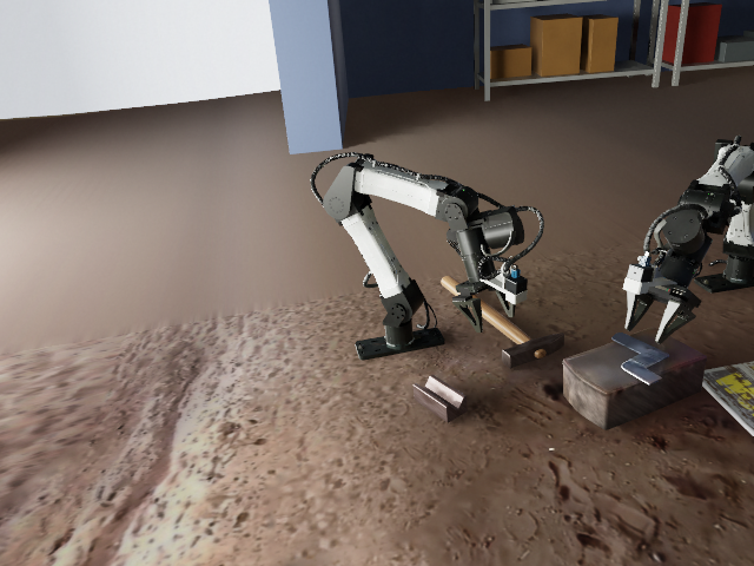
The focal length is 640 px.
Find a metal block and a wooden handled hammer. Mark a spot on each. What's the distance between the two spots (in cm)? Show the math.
Metal block: at (600, 394), depth ≈ 111.3 cm
Wooden handled hammer: at (531, 347), depth ≈ 133.7 cm
Difference across the image ≈ 8.8 cm
Depth difference = 133.7 − 111.3 = 22.4 cm
Distance = √(difference across the image² + depth difference²) = √(8.8² + 22.4²) = 24.1 cm
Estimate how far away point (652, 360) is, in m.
1.169
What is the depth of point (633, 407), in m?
1.141
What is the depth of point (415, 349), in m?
1.437
